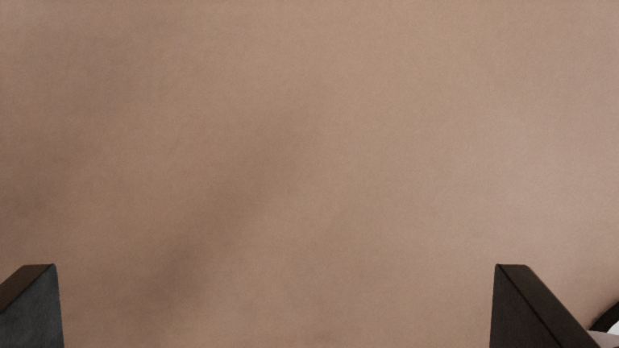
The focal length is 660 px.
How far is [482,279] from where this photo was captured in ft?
1.397

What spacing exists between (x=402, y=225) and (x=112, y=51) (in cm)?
19.0

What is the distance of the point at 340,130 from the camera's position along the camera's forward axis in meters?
0.341

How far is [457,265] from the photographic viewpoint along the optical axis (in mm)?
412

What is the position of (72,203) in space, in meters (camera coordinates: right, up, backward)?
(-0.108, -0.013, -0.301)

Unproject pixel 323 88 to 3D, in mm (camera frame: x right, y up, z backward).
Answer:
(7, 43, -327)

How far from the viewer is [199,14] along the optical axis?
0.950 ft

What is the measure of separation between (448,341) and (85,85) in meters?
0.285

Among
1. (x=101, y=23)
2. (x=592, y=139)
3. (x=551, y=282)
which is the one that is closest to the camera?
(x=101, y=23)

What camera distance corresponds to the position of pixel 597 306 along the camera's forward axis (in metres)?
0.485

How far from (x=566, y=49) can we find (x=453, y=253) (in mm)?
137

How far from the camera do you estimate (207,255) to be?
33.9cm

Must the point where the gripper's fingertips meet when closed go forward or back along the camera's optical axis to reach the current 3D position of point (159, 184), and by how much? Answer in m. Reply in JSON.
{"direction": "forward", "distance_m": 0.169}

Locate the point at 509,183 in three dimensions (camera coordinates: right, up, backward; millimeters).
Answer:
(122, -6, -402)

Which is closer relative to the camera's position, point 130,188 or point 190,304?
point 130,188

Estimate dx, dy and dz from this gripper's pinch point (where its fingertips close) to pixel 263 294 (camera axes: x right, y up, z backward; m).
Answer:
(-0.018, -0.042, -0.218)

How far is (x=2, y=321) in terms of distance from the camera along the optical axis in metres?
0.106

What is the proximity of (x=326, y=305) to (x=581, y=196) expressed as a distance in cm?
18.6

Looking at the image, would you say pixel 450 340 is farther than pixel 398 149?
Yes

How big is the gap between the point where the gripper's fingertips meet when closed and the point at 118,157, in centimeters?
17.8

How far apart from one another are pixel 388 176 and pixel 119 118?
14.9 centimetres

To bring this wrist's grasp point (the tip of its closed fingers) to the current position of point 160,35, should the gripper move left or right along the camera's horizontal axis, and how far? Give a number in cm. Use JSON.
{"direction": "left", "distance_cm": 5.8}

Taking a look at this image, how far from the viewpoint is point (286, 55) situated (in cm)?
31.3

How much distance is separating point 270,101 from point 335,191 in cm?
6.6

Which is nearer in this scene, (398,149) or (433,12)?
(433,12)

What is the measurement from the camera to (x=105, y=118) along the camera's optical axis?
291mm

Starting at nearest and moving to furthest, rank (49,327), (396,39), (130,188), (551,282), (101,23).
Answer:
(49,327) < (101,23) < (130,188) < (396,39) < (551,282)
